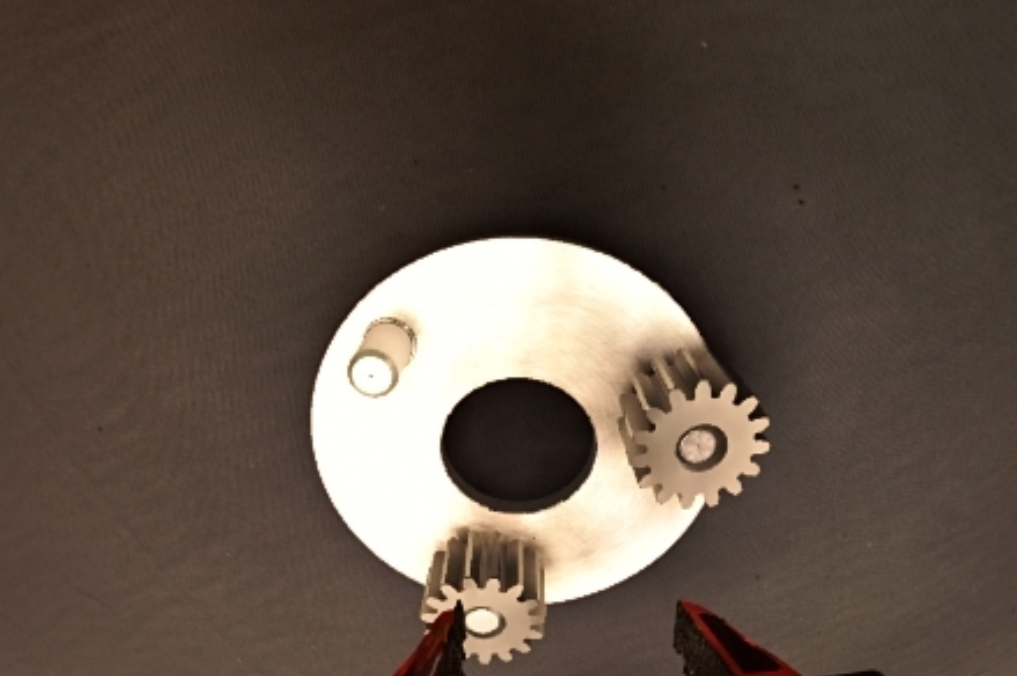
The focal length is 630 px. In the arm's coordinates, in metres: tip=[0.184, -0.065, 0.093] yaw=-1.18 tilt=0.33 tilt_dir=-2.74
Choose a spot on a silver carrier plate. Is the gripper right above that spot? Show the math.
Silver carrier plate: at (401, 482)
Where the gripper would land: (562, 521)
Offset right in the picture ≈ -0.054 m
Offset up in the picture ≈ 0.015 m
Picture right, in the arm's axes = (cos(yaw), sin(yaw)) = (cos(-1.18), sin(-1.18)) = (0.381, -0.925)
Picture up, in the arm's axes = (-sin(yaw), cos(yaw)) = (0.925, 0.381)
Move = offset right · picture right + offset up · picture up = -0.054 · (0.381, -0.925) + 0.015 · (0.925, 0.381) = (-0.007, 0.056) m
Target = tip + move = (0.184, -0.065) + (-0.007, 0.056) = (0.177, -0.009) m
Length of the move = √((-0.007)² + 0.056²) = 0.056 m
Lined up (within 0.02 m)? 0.056 ≥ 0.02, so no
